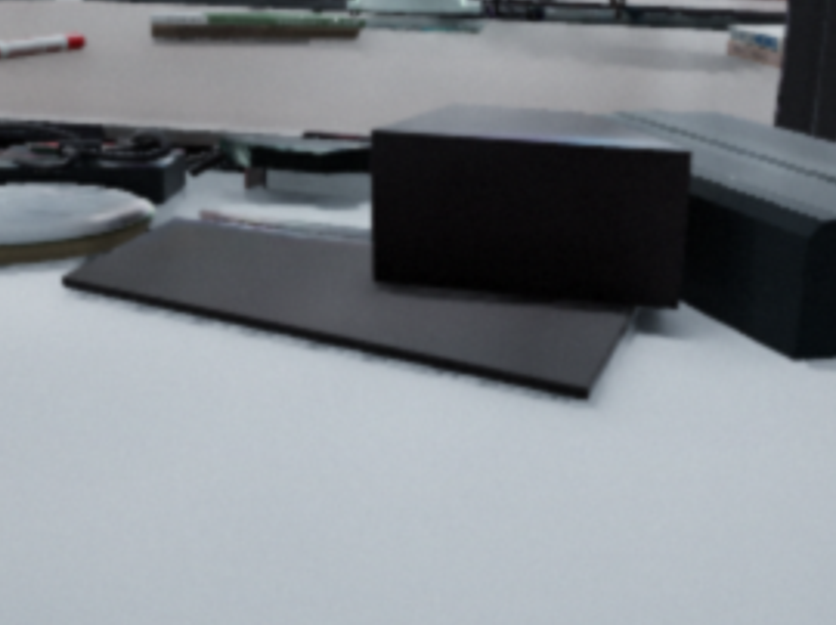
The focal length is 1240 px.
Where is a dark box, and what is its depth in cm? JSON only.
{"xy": [577, 181], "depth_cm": 49.1}
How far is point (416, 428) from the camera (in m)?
0.40
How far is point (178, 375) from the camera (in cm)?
43.7
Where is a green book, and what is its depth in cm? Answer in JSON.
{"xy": [335, 26], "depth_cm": 141.9}
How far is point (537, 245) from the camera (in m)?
0.51
